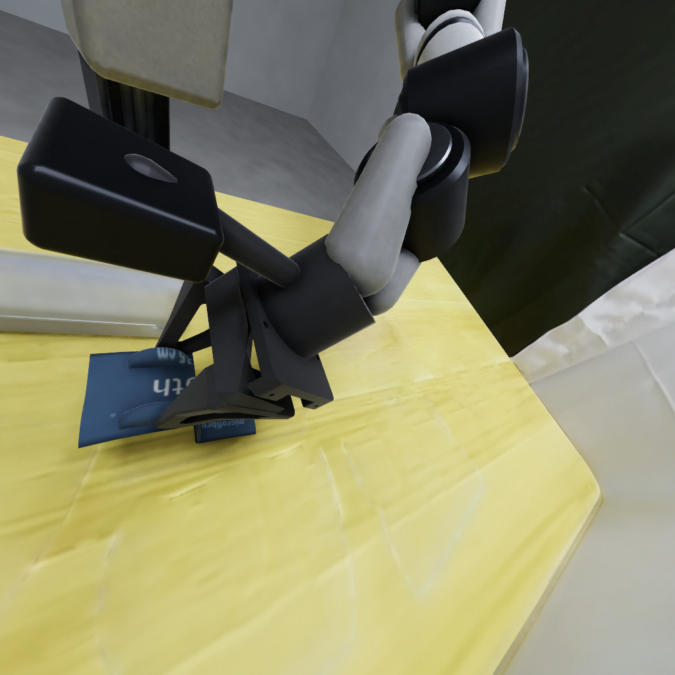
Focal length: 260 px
Which of point column 210, row 414 and point column 57, row 230 is at the greater distance from the camera?

Point column 210, row 414 is farther.

Give the range difference of point column 86, row 85 relative to point column 103, row 356. (in cm)

It's 28.3 cm deeper.

how far past the dark blue cloth at column 138, row 387 is point column 24, row 277, depth-wise
(in cm)

About 2.9 cm.

Give me the range from the camera to point column 57, row 201. (in cm)

Point column 57, row 201 sits about 5.7 cm away.

What depth would a depth sensor at the camera report for point column 149, row 64, in cm?

Looks like 33.1 cm.

